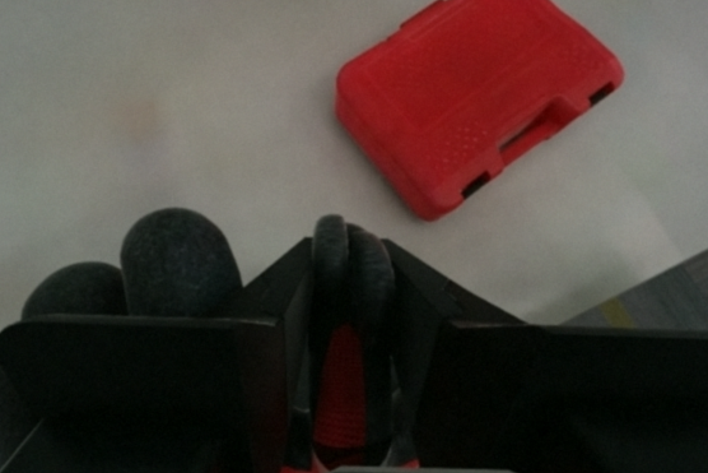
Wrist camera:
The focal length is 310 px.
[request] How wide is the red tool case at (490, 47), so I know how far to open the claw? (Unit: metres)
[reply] 0.283 m.
